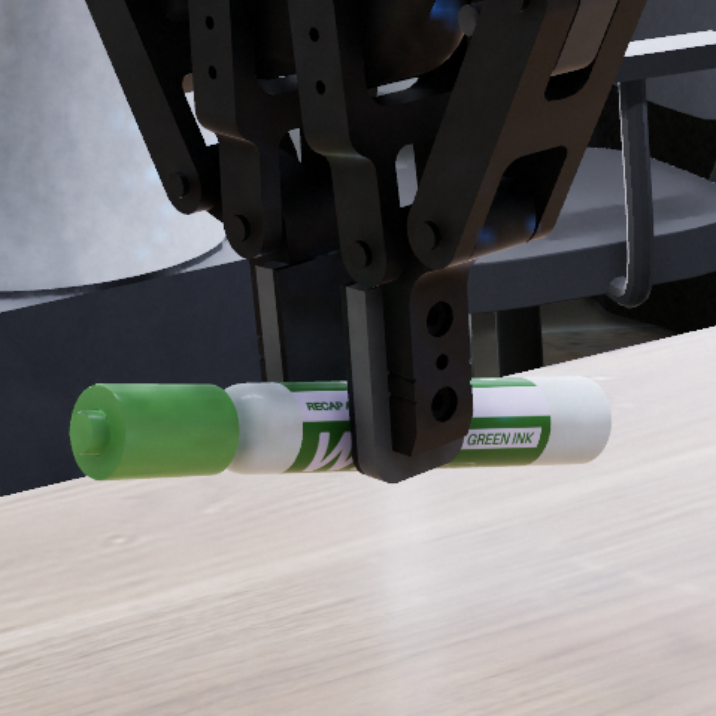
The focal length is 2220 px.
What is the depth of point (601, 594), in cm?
60.4
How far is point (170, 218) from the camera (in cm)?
96.6
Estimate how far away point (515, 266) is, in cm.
233.8
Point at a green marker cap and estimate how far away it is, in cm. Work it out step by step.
Location: (146, 424)
Opposite edges: (70, 432), (240, 432)
Size in the image = 240 - 70 = 170 px
Actual size ≈ 3.0 cm
Distance from the camera = focal length · actual size / size in the image = 2220 · 3.0 / 170 = 39.2 cm
